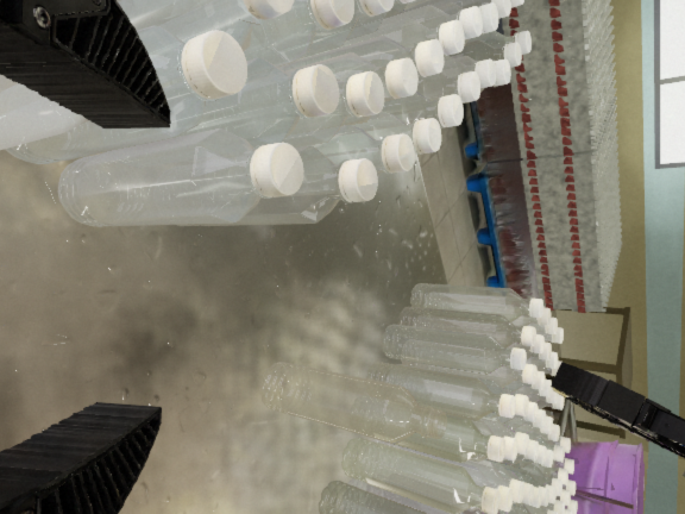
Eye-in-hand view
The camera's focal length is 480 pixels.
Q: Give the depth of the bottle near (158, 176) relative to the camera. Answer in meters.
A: approximately 0.288 meters
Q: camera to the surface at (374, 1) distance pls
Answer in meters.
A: approximately 0.343 meters
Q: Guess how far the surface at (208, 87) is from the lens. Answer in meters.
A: approximately 0.225 meters
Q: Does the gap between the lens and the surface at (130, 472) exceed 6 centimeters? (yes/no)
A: yes
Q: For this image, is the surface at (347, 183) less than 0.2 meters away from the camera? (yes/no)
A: no
